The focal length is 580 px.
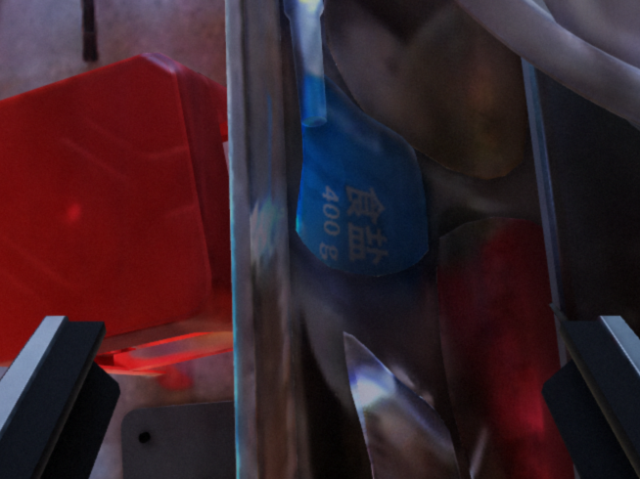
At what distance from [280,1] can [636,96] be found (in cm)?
33.8

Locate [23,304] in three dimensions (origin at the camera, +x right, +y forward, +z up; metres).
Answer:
(-0.291, 0.565, -0.064)

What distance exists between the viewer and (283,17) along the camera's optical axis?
44.3 centimetres

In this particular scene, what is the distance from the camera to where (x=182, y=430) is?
0.930 meters

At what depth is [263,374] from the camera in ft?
1.127

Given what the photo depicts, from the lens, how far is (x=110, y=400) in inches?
4.71

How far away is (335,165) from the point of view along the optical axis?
36.9 cm

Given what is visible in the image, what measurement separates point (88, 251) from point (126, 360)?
1.044 ft

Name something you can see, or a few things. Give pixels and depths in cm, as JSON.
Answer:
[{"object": "slender translucent tube", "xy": [308, 74], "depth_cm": 35.6}, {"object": "crumpled silver packet", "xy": [422, 468], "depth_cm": 33.0}, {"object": "blue plastic packet", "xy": [343, 223], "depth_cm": 36.4}]

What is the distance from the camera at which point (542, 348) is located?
1.191 ft

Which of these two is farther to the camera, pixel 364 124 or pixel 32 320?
pixel 32 320

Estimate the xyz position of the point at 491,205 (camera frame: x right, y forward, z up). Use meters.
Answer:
(0.116, 0.394, 0.023)

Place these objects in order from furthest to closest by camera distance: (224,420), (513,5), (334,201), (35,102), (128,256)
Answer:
(224,420) > (35,102) > (128,256) > (334,201) > (513,5)

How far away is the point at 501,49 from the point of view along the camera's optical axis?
15.17 inches

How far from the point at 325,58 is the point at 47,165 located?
12.68 inches

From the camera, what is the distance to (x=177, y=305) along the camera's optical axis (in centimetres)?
53.1

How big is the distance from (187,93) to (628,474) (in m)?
0.540

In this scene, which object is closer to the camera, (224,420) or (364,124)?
(364,124)
